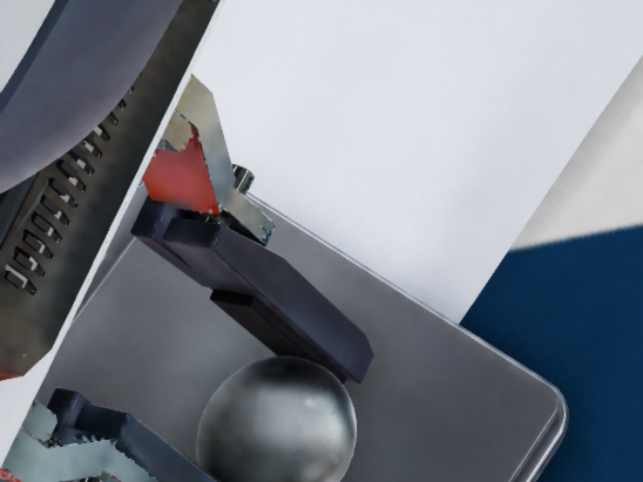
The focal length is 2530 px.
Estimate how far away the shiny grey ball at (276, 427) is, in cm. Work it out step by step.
True size ≈ 3.1 cm
Opposite edges: (220, 385), (342, 476)
Apparent size = sqrt((342 - 220)^2 + (476 - 385)^2) = 152 px
Depth = focal length * true size / apparent size = 2530 * 3.1 / 152 = 51.6 cm
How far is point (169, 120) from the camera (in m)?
0.464
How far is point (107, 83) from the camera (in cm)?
24.7
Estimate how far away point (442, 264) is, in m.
0.569
